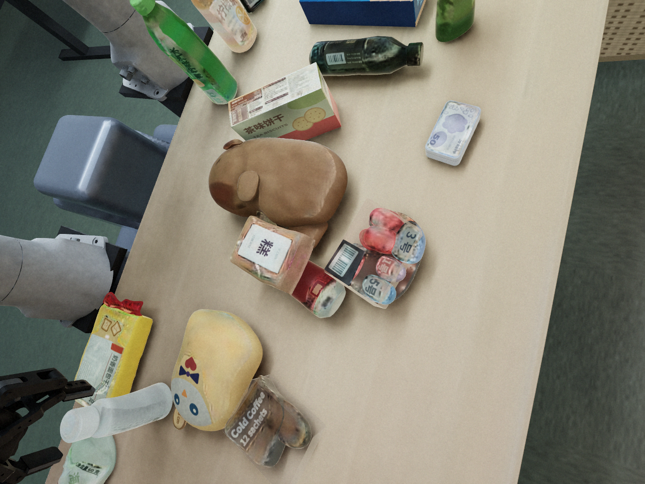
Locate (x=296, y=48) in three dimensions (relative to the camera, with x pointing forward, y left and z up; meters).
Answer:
(0.614, 0.049, 0.366)

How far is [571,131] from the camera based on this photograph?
415mm

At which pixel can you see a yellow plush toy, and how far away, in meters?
(203, 400), 0.444 meters

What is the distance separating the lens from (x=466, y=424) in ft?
1.250

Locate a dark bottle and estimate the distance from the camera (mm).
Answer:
(332, 55), 509 mm

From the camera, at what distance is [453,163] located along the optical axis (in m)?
0.449

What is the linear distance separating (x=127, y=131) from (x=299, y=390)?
70.0 centimetres

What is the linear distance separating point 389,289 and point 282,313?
0.181m

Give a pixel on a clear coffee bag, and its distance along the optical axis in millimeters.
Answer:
(280, 417), 411 millimeters

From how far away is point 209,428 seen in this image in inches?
17.74

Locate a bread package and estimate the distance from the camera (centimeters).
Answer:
[261, 254], 42.9 centimeters

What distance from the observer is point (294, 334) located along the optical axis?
0.482 metres

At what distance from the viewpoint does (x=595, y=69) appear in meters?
0.422

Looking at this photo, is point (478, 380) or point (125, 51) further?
point (125, 51)

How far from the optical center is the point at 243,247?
0.444 metres

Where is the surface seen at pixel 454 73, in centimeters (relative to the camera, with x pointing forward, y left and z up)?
(49.0, -19.9, 25.4)

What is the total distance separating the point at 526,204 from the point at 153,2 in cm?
58.7

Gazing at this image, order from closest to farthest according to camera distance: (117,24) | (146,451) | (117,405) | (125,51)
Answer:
(117,405) → (146,451) → (117,24) → (125,51)

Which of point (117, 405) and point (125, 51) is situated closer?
point (117, 405)

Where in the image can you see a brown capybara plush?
(274, 186)

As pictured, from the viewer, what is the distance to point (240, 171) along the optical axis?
0.483 metres

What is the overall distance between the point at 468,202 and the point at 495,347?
185 mm
